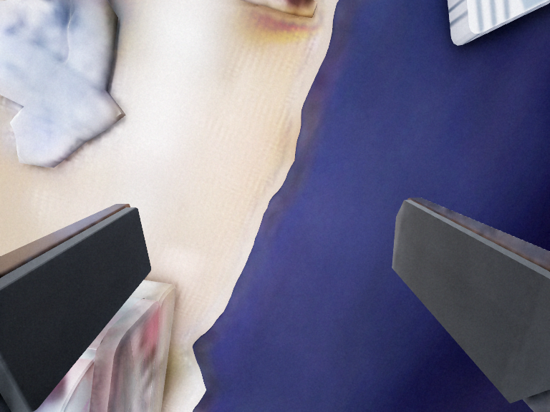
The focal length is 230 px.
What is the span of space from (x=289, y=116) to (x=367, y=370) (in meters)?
0.201

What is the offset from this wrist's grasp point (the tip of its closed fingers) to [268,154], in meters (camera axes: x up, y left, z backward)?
(0.045, 0.003, -0.079)

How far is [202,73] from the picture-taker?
0.142 metres

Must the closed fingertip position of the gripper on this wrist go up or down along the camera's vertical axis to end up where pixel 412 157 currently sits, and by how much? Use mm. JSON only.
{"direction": "up", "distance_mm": 42}

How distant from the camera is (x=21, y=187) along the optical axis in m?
0.153

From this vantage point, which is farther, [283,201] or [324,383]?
[324,383]

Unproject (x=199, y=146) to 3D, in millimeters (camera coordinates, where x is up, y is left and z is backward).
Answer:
(39, 50, -151)

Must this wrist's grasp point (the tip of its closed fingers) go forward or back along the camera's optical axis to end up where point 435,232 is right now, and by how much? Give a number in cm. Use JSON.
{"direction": "back", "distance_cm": 1.7}

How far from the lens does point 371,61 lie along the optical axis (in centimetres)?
13.9

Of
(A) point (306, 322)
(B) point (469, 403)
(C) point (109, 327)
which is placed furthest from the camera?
(B) point (469, 403)

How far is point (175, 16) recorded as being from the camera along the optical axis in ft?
0.447

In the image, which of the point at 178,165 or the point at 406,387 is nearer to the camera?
the point at 178,165

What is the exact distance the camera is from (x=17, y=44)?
129 mm

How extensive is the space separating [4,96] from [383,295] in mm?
283

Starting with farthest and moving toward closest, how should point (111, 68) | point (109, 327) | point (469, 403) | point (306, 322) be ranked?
point (469, 403) → point (306, 322) → point (111, 68) → point (109, 327)

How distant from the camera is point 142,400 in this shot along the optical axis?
0.491ft

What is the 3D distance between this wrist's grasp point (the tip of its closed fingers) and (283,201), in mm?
82

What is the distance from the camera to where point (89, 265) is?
0.050 meters

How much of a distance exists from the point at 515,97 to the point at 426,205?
15.3 centimetres

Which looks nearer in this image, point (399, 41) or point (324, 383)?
point (399, 41)

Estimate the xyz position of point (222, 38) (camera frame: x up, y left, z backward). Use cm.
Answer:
(10.2, 3.2, -13.9)

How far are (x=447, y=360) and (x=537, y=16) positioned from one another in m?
0.240

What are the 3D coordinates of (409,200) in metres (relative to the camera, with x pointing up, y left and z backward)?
(0.002, -0.040, -0.069)

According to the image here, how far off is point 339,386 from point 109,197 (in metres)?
0.224

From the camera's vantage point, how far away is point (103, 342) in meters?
0.113

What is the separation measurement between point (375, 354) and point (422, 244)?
0.532 ft

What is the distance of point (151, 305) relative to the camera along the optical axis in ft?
0.454
